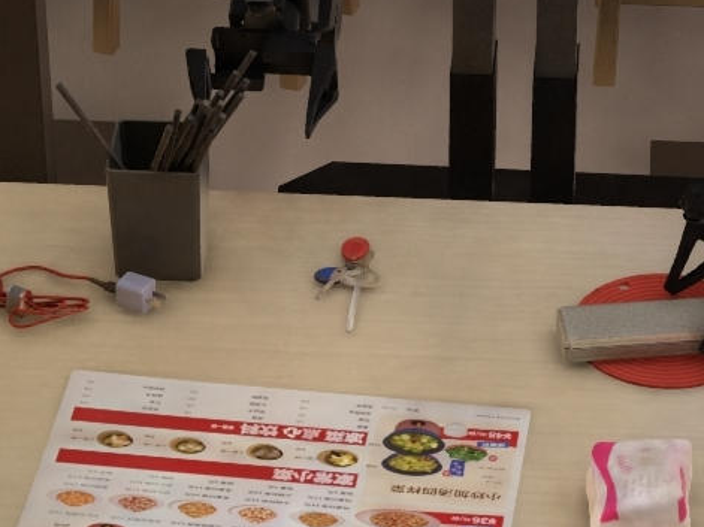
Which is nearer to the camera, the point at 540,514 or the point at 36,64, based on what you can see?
the point at 540,514

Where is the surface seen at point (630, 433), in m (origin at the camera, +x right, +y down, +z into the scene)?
(0.250, 0.154, 3.133)

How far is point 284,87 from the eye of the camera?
4996 mm

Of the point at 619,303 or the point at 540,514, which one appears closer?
the point at 540,514

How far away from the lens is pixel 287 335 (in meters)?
3.260

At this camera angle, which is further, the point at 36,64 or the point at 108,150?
the point at 36,64

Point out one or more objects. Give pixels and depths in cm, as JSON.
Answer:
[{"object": "lilac charger plug", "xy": [127, 297], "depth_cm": 328.2}, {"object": "red charging cable", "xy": [18, 306], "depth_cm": 327.4}, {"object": "white tissue pack", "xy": [640, 478], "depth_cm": 298.6}, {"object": "grey glasses case", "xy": [579, 329], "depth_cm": 321.3}]

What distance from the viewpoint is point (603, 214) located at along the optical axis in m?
3.419

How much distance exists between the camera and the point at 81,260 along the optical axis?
3361mm

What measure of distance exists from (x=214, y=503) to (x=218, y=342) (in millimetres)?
239

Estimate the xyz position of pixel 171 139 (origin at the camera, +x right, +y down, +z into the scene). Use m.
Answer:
(-0.167, -0.114, 3.212)

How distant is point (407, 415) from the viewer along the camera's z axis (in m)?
3.155

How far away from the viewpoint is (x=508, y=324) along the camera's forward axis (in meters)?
3.270

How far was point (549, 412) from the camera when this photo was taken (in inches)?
124.38

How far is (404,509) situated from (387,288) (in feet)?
1.093

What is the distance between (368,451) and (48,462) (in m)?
0.285

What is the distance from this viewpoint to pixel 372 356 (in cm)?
323.2

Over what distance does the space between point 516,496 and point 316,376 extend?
25.1 centimetres
